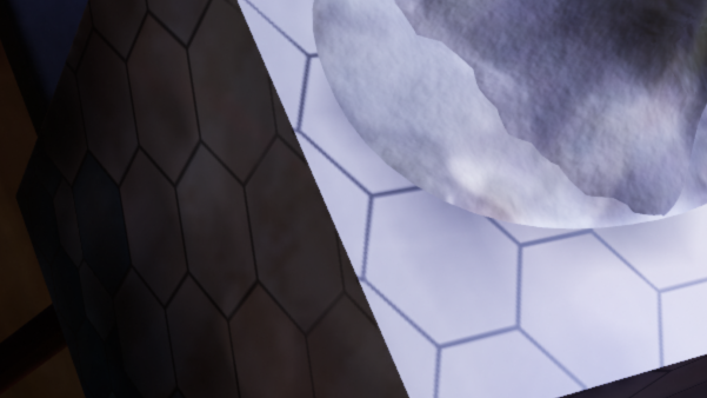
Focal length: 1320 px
Given point (404, 393) and point (471, 81), return the one closer to the camera.
point (404, 393)
Given point (226, 358) and point (600, 367), return the one closer to the camera.
point (600, 367)
Quick one: depth of point (525, 221)? Report lengths in mm. Just the number.
209
